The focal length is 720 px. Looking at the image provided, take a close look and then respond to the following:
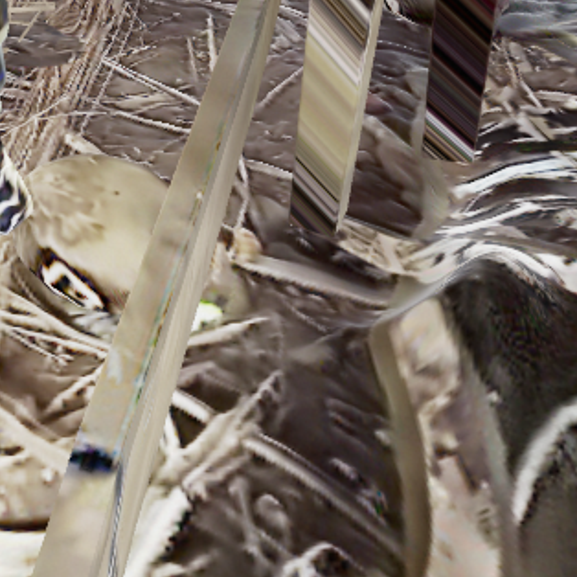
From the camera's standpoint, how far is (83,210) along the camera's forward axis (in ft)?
2.085

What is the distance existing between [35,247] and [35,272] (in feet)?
0.077

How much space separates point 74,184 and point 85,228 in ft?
0.165

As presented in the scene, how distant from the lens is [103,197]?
2.122 feet

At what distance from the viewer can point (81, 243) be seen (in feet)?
2.052

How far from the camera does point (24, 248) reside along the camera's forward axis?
2.075 feet

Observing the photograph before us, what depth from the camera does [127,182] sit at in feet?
2.182

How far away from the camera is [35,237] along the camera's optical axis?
24.74 inches

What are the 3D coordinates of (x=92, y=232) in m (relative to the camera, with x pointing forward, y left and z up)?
(0.630, 0.176, 0.052)

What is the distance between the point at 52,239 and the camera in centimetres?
62.5

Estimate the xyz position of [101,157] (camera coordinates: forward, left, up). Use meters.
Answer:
(0.683, 0.184, 0.131)

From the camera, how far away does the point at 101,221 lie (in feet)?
2.083

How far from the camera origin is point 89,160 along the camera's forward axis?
0.673m

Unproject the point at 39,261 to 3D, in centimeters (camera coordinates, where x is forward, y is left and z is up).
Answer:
(62.7, 22.3, 2.5)
